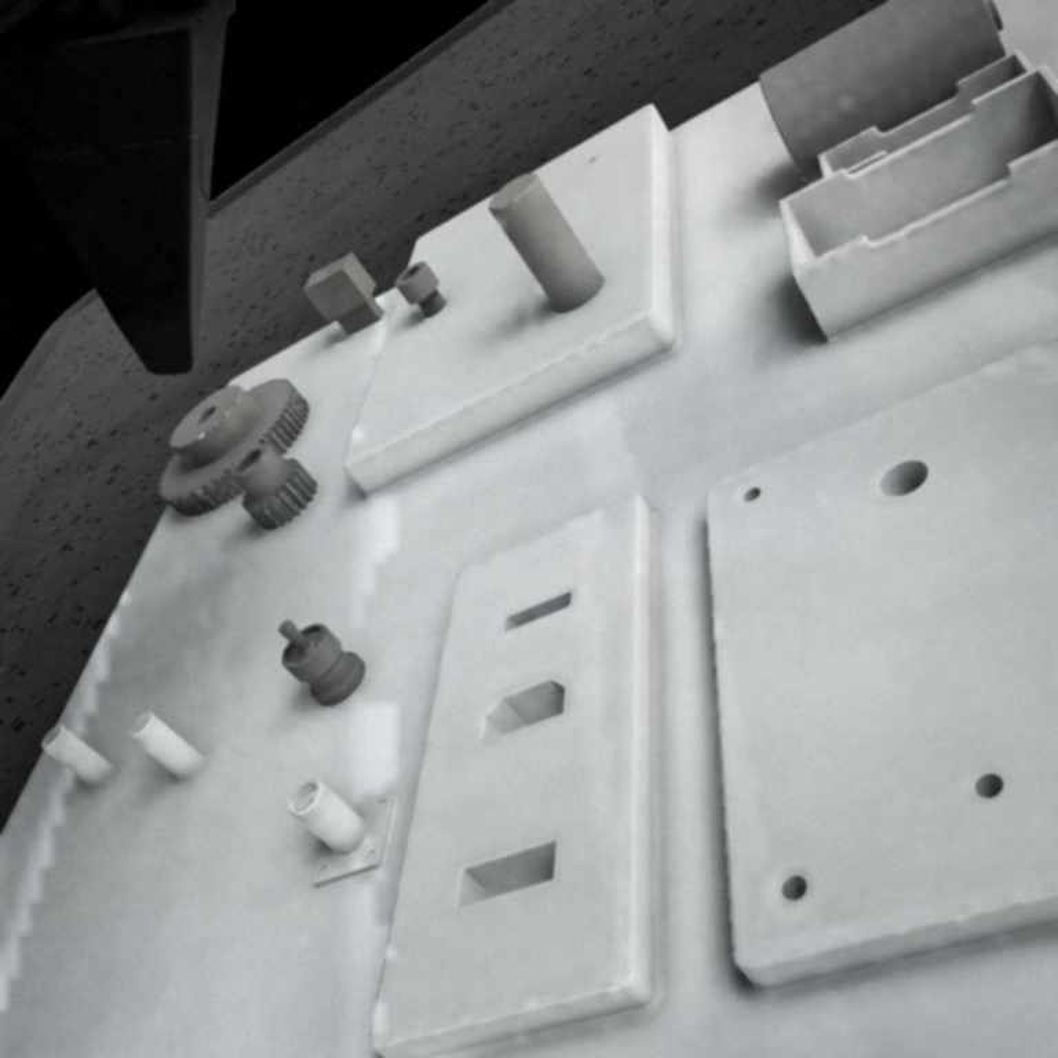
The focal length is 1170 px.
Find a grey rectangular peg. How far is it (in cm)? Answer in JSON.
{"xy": [345, 285], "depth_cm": 44.7}
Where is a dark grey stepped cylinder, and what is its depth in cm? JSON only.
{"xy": [317, 653], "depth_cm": 27.4}
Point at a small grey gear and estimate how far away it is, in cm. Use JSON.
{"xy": [272, 492], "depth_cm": 36.8}
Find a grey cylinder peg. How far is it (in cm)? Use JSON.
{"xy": [544, 222], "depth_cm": 31.6}
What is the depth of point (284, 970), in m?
0.225
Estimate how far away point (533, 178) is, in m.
0.315
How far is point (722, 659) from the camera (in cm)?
20.7
